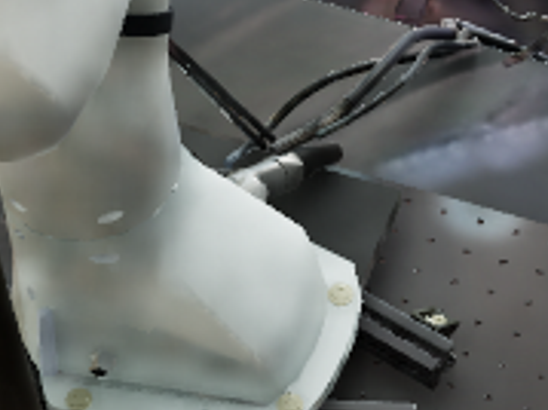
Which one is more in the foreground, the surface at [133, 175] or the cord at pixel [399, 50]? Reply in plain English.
The surface at [133, 175], I think.
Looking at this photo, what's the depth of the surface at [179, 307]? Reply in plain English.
Depth: 1.35 m.
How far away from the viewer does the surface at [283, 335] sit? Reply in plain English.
1.38 m, roughly.
